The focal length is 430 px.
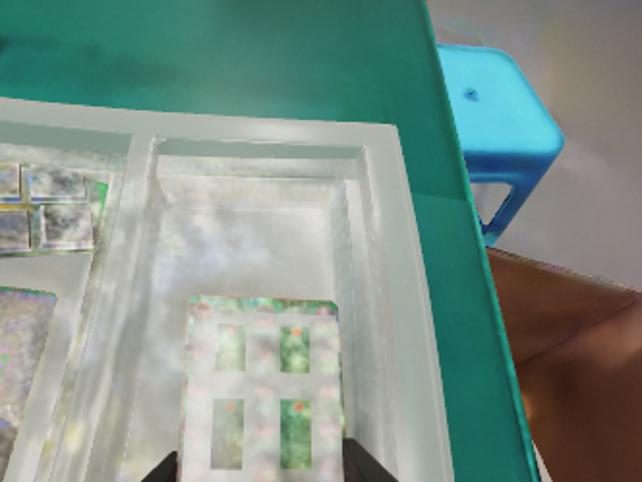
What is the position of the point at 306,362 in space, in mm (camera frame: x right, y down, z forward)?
(-4, 32, 109)

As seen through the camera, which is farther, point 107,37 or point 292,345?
point 107,37

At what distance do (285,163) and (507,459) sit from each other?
14.0 centimetres

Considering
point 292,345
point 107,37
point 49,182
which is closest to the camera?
point 292,345

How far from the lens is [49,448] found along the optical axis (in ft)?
0.343

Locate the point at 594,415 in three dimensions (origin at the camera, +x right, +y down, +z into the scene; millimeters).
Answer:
(431, 281, 705)

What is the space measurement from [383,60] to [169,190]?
0.188 metres

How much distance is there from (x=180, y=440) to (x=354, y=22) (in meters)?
0.299

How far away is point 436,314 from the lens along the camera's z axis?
0.623ft

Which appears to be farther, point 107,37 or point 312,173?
point 107,37

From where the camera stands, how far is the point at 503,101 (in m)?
0.908

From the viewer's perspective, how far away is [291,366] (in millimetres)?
107

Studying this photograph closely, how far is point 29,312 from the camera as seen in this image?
12.6 centimetres

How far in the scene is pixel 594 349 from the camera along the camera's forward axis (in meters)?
0.754

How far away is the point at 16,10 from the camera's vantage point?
0.239 metres

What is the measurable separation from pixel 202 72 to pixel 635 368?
0.732 m

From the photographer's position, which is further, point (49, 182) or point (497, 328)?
point (497, 328)

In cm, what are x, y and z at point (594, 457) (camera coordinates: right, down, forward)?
(41.8, 33.8, 67.6)

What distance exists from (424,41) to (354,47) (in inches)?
2.21

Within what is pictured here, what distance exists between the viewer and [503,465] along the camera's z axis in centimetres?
15.7

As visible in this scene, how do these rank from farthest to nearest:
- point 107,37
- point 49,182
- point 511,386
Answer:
point 107,37, point 511,386, point 49,182

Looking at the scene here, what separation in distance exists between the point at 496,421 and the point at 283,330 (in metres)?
0.106

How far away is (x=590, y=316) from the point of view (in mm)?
763
